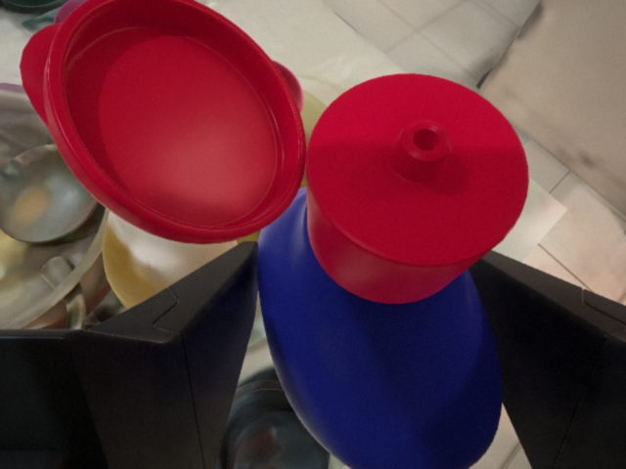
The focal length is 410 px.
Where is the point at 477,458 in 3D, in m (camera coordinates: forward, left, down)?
(0.072, -0.029, 0.040)

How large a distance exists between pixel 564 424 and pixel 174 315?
0.07 meters

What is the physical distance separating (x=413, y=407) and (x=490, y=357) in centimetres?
2.0

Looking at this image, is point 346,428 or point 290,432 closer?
point 346,428

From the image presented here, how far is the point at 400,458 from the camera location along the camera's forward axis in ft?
0.23

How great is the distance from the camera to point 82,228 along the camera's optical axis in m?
0.32

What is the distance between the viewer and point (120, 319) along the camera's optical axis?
0.06 meters

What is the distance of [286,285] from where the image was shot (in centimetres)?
8.2

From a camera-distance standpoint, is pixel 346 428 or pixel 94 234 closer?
pixel 346 428

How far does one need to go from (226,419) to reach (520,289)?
65mm

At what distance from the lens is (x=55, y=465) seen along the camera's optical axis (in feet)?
0.14

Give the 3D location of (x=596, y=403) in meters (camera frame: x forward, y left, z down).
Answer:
(0.063, -0.044, 0.026)

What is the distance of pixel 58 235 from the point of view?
0.30m

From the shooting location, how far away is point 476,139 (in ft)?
0.16

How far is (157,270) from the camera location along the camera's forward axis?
193mm

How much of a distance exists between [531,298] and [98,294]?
352mm

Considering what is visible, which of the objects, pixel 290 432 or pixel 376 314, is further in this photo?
pixel 290 432
